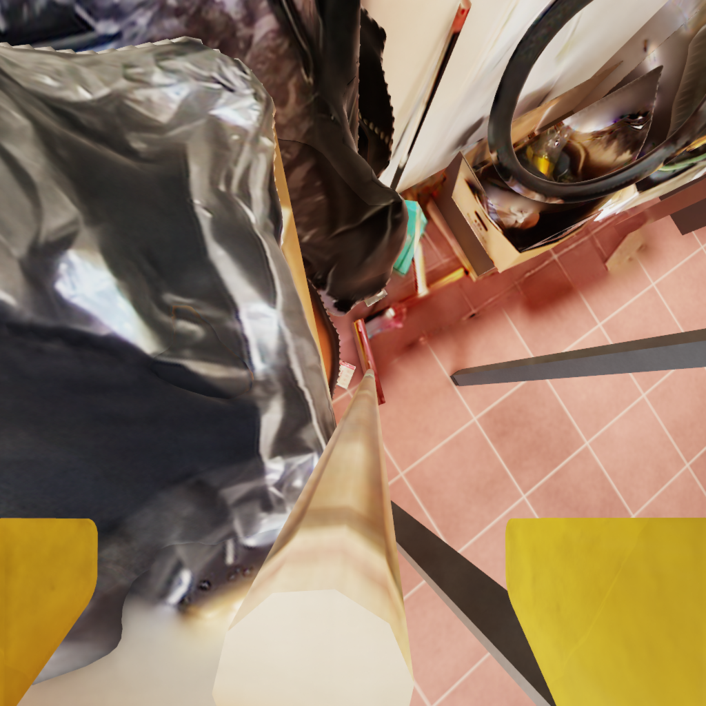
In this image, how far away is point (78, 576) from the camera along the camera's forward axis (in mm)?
73

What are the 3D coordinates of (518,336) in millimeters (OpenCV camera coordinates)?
(584, -57, 1438)

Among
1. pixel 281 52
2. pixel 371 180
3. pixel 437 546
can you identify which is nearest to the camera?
pixel 281 52

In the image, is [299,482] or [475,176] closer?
[299,482]

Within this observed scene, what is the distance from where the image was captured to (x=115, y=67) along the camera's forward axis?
21.1cm

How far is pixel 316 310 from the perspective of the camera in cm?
52.0

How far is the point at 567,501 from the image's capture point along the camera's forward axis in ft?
4.604

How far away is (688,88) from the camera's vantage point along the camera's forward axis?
1157 millimetres

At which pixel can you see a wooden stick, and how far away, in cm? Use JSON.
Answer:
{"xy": [338, 542], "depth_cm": 6.0}

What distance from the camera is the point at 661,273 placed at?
1603mm

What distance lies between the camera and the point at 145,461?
0.184 m

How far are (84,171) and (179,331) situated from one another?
86mm

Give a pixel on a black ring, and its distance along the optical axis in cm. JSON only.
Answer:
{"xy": [507, 97], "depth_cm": 87.3}

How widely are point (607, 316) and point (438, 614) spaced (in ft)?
3.943

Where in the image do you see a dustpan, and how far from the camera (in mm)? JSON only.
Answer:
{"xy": [445, 57], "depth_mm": 700}

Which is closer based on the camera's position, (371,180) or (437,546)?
(371,180)

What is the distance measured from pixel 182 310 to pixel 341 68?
303 mm

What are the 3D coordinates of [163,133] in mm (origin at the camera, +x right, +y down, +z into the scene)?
(-104, -120, 224)

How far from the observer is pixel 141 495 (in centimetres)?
18.7

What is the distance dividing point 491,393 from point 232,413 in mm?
1308
